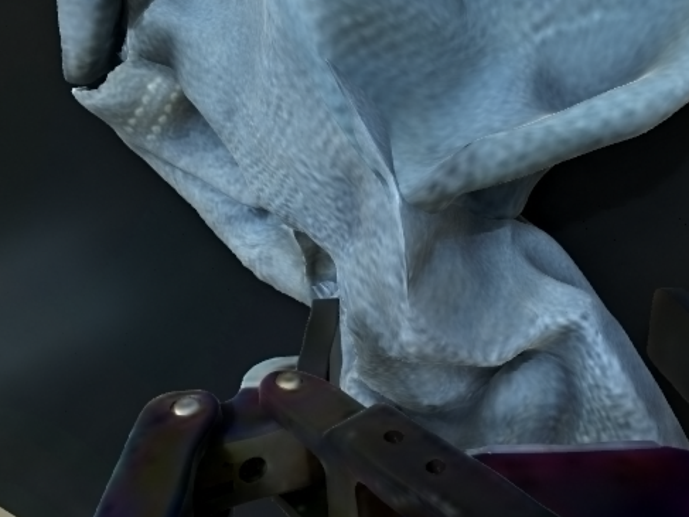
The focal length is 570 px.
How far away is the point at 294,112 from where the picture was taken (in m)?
0.164

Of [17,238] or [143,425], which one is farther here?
[17,238]

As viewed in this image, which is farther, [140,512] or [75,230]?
[75,230]

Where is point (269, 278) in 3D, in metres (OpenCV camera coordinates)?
(-0.032, 0.008, 0.250)

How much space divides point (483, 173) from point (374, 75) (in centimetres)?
3.9

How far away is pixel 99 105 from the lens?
22.0cm

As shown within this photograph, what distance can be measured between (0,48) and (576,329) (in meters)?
0.269

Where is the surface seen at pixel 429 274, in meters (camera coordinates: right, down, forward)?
(0.022, 0.004, 0.147)

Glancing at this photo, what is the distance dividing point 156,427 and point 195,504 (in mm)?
18

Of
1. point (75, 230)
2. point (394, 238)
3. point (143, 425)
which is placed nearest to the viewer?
point (143, 425)

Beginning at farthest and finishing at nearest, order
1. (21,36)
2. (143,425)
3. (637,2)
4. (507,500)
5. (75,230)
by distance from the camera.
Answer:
(75,230) → (21,36) → (637,2) → (143,425) → (507,500)

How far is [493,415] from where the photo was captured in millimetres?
180

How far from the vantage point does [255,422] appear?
110 mm

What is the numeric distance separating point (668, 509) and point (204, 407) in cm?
7.8

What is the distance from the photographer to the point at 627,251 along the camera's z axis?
200 millimetres

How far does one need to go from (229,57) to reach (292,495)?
138 millimetres

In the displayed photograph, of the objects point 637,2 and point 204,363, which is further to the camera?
point 204,363

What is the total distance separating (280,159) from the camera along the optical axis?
0.178 meters

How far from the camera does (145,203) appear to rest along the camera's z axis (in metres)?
0.267

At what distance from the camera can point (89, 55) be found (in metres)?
0.226

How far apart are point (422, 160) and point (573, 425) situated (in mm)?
99

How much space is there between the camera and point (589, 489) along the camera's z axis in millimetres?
85

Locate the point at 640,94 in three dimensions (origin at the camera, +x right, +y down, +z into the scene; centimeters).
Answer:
(7.5, -4.2, 13.9)
